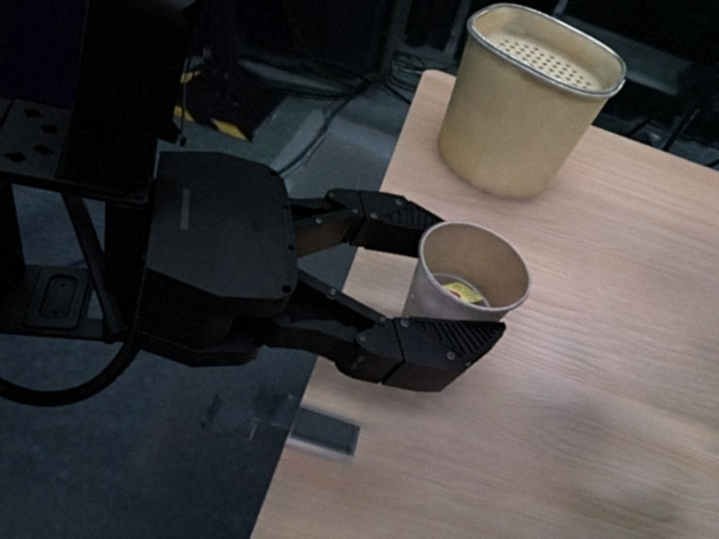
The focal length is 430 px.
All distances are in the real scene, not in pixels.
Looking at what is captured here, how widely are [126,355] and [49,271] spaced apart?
2.89 inches

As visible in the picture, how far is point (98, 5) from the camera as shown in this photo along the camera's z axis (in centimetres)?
11.0

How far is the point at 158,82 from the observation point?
0.126 meters

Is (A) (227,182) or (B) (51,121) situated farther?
(A) (227,182)

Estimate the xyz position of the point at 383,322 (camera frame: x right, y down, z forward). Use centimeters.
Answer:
(1.2, 2.5, 20.2)

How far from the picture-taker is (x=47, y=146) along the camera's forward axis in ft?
0.514

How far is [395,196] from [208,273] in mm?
145

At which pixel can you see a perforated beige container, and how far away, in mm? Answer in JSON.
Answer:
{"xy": [497, 16], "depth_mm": 420}

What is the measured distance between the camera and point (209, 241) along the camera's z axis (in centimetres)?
17.2

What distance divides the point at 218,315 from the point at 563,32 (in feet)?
1.472

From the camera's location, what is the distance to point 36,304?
0.216 m

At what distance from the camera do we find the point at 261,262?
0.176 metres

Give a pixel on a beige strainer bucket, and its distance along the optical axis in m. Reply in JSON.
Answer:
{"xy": [521, 150], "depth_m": 0.384}

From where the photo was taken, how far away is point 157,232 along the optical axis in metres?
0.165

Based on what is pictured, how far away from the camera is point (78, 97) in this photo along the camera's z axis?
0.126 m

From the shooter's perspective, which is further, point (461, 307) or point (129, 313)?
point (461, 307)

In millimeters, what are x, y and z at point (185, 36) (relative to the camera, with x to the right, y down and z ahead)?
(-44, -60, 118)

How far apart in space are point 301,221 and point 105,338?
107 mm

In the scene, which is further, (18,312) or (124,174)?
(18,312)
